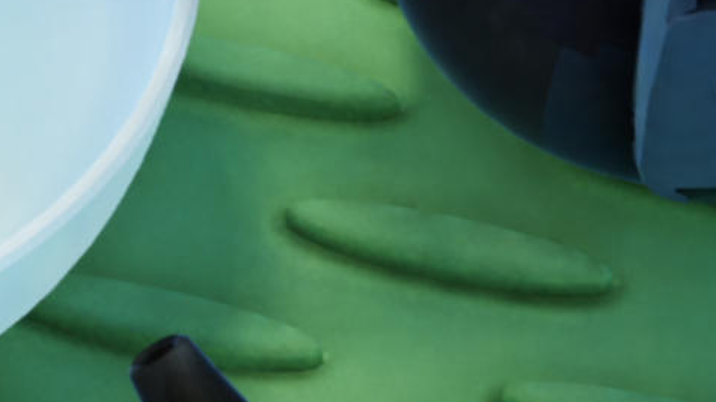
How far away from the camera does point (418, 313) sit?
55.3 centimetres

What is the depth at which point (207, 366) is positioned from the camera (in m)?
0.486

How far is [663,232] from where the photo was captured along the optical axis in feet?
1.837

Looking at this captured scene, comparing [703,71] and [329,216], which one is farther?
[329,216]

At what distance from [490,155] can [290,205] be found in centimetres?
2.8

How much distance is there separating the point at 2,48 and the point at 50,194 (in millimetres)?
27

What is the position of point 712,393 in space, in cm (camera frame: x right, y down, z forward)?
(4.4, 2.4, 54.5)

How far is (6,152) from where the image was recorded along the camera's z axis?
548 mm

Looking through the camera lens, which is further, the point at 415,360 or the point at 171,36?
the point at 415,360

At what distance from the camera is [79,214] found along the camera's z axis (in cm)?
49.3

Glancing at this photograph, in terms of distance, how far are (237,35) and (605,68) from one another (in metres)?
0.072

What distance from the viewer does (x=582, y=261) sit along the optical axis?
55.3 centimetres

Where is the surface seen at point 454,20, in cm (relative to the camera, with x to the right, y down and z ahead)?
(1.2, -2.2, 53.3)

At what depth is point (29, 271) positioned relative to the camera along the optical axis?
49.4cm

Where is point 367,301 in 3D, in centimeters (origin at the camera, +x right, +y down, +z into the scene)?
(0.1, 1.3, 55.4)

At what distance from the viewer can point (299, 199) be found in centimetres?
56.3

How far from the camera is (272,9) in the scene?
0.581 metres

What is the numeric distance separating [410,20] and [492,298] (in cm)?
3.8

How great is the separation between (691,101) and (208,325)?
7.7 centimetres

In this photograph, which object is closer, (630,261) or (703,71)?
(703,71)

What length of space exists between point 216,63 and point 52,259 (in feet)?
0.259
